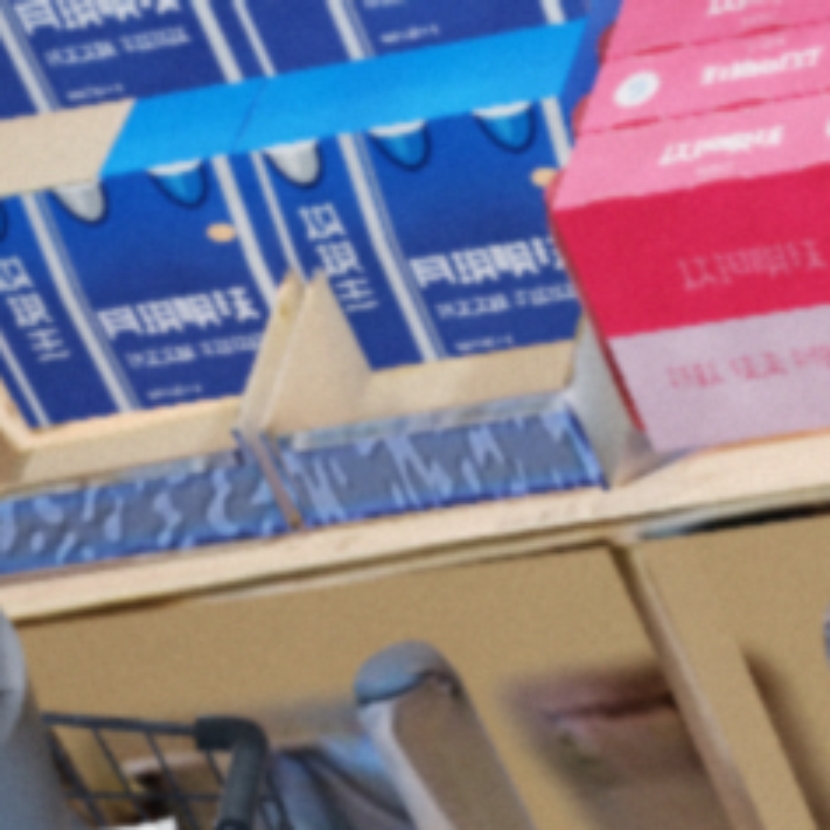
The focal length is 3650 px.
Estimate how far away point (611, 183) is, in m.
1.89
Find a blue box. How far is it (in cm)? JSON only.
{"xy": [162, 236], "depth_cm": 208.2}
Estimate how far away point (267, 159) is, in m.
2.03
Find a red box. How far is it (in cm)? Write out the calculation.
Pixel: (803, 204)
Edge pixels: (739, 109), (795, 430)
Apparent span = sqrt((795 - 739)**2 + (430 - 109)**2) = 326 px
Physical span ~ 17.7 cm
Depth = focal length * physical span / apparent span = 3650 * 17.7 / 326 = 198.2 cm
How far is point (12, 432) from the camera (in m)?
2.17
